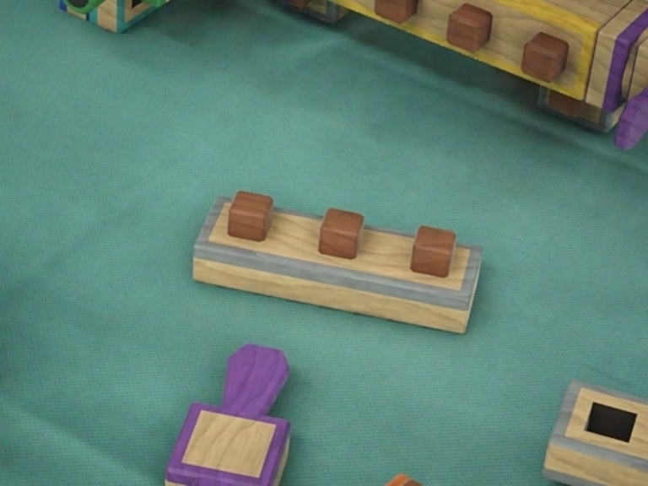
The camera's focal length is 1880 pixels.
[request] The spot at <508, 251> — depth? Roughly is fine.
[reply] Around 68 cm.
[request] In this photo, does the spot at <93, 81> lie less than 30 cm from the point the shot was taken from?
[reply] No.
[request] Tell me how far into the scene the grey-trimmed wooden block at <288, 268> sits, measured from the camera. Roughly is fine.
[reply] Around 64 cm.
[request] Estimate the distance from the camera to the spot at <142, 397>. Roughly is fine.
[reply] Around 60 cm.
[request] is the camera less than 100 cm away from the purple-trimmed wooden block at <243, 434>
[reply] Yes.
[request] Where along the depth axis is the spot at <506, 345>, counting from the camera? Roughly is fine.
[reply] Around 63 cm.
